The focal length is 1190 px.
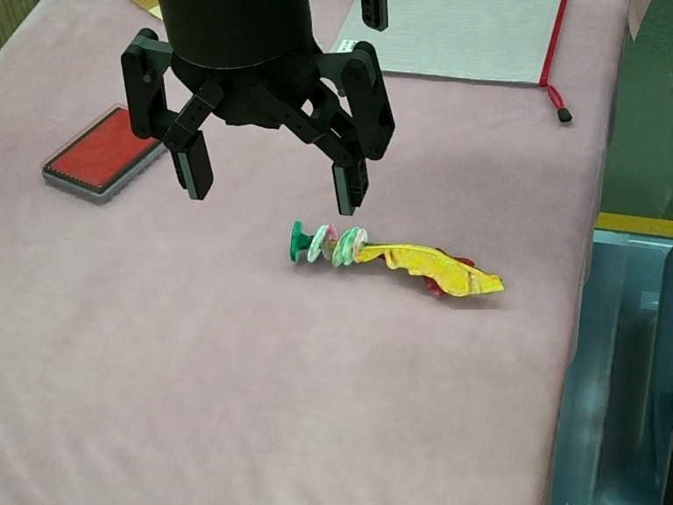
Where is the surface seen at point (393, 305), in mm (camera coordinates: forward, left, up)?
(1043, -50, -47)

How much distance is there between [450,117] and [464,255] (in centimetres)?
21.1

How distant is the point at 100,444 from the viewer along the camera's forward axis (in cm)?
95.7

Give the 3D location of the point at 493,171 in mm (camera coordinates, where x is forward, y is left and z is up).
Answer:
(1167, -154, 80)

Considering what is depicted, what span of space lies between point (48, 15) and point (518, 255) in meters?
0.711

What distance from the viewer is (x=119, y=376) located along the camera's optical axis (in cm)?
100.9

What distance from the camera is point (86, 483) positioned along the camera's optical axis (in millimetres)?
929

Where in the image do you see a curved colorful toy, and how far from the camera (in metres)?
(428,263), 1.042 metres

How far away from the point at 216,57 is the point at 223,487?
431mm

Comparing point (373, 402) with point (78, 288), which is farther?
point (78, 288)

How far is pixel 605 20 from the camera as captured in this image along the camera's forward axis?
53.05 inches

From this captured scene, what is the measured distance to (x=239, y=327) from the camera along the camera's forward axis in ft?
3.411

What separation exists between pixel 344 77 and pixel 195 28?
0.079m

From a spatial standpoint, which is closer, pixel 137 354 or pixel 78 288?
pixel 137 354

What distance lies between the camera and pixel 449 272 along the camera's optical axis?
1034mm

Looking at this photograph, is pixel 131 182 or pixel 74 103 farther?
pixel 74 103

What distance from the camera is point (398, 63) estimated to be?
1.310m

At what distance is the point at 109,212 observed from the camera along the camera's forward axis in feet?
3.844
